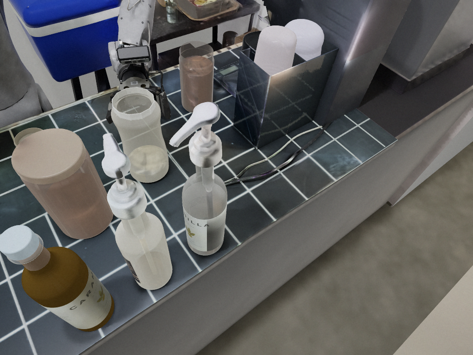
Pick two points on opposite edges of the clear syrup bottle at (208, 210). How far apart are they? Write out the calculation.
Physical size ≈ 7.1 cm
Edge pixels: (183, 210), (226, 210)
Size in pixels = 226 − 183 = 43 px
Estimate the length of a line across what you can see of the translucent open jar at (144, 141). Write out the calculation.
Physical size ≈ 21.3 cm
Edge pixels: (127, 88), (158, 180)
Size in pixels = √((158 − 127)² + (180 − 88)²) = 97 px
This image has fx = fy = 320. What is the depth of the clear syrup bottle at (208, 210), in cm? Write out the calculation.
Distance = focal length × physical size ÷ size in pixels = 320 × 7.1 ÷ 43 = 52.8 cm
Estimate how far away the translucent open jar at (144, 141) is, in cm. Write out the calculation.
Distance = focal length × physical size ÷ size in pixels = 320 × 21.3 ÷ 97 = 70.3 cm
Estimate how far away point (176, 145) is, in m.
0.361
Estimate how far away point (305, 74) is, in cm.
72.0
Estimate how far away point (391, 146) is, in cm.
90.3
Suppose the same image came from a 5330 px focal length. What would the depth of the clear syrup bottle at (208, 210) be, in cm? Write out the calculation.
Distance = focal length × physical size ÷ size in pixels = 5330 × 7.1 ÷ 43 = 880.1 cm
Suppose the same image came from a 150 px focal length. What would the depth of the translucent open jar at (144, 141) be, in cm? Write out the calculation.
Distance = focal length × physical size ÷ size in pixels = 150 × 21.3 ÷ 97 = 32.9 cm
